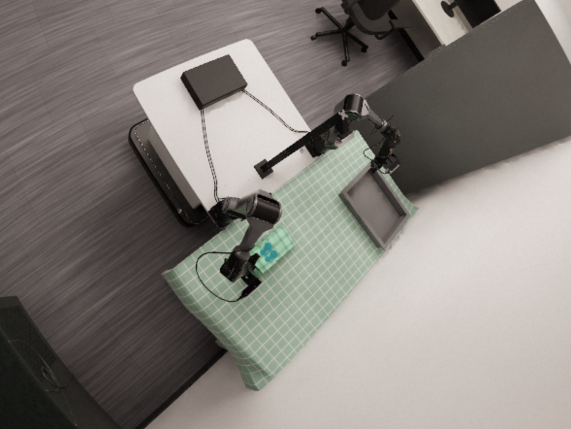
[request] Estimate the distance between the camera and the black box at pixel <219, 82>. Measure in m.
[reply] 1.53 meters.
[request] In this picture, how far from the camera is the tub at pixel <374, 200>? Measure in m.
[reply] 1.89 meters.
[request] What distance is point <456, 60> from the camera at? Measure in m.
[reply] 1.63 meters.
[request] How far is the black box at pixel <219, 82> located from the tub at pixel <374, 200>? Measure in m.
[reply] 1.00 meters.
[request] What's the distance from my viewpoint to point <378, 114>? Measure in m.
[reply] 2.22 meters.
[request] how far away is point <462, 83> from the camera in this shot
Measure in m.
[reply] 1.68 meters.
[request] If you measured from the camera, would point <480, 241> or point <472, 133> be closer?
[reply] Point <480, 241>.
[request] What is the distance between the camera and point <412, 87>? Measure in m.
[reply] 1.93 meters.
